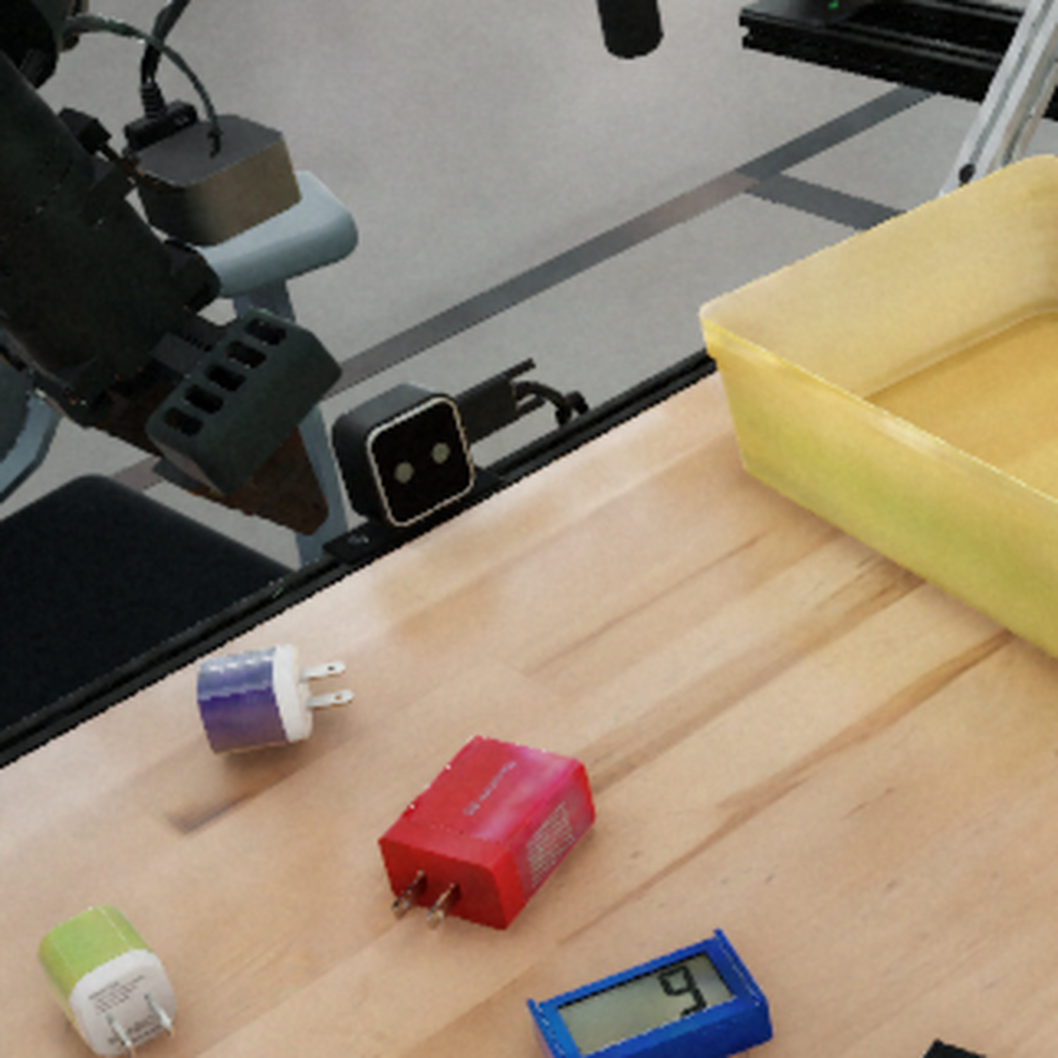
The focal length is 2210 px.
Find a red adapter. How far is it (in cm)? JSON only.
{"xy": [530, 793], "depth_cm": 68.7}
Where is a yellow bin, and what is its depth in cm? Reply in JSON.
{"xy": [984, 399], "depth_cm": 88.2}
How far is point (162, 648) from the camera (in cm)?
84.9
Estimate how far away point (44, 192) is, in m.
0.660
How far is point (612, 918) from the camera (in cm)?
67.2
